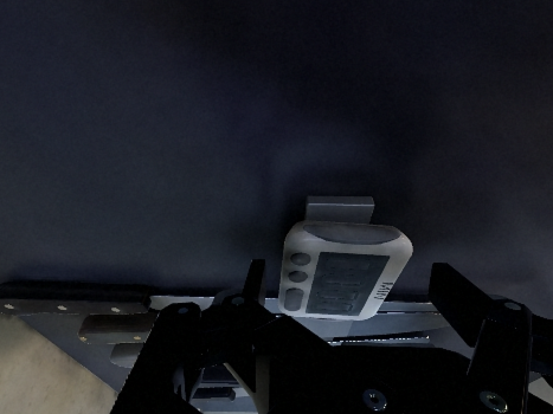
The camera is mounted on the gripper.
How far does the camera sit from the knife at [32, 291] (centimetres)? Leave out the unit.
20.4
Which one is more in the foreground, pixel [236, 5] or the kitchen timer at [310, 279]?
pixel [236, 5]
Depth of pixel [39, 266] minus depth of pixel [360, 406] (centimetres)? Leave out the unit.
13.9
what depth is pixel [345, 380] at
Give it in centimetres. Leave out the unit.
6.8
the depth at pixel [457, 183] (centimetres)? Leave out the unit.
14.4
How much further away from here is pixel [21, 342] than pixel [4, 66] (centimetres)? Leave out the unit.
14.8
